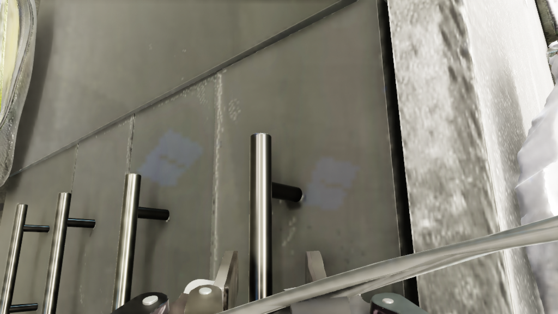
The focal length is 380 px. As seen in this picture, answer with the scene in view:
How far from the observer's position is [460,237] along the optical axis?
0.146m

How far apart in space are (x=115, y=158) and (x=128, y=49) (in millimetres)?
125

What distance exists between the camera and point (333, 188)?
206 millimetres

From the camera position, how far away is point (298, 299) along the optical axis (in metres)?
0.094

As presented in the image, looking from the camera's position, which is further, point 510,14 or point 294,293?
point 510,14

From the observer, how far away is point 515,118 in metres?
0.212

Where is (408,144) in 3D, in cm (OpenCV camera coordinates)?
(5.7, -0.6, 16.7)

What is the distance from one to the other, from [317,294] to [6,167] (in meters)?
0.666

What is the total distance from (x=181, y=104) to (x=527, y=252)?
0.886 feet

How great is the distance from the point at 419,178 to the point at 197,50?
0.752 feet

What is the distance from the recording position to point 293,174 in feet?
0.746

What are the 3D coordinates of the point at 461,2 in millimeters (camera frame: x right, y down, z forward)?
(79, -67, 163)

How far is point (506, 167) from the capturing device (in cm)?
16.5

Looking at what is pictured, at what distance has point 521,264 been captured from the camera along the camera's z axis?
152 millimetres

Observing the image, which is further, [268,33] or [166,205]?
[166,205]

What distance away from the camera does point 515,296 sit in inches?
5.29

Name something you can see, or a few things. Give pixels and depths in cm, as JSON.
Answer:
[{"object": "drawer", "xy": [169, 264], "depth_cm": 29.6}]

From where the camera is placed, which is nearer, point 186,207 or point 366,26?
point 366,26
